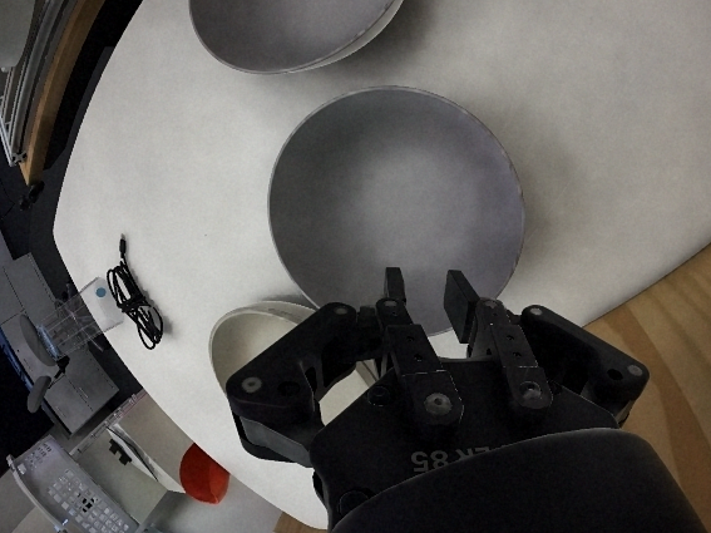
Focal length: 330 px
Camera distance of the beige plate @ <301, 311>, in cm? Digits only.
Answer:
30
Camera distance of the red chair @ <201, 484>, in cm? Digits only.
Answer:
74
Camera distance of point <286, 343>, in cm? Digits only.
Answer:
10
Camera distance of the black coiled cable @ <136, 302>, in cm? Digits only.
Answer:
41
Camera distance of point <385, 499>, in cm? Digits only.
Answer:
4
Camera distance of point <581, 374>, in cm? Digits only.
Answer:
11
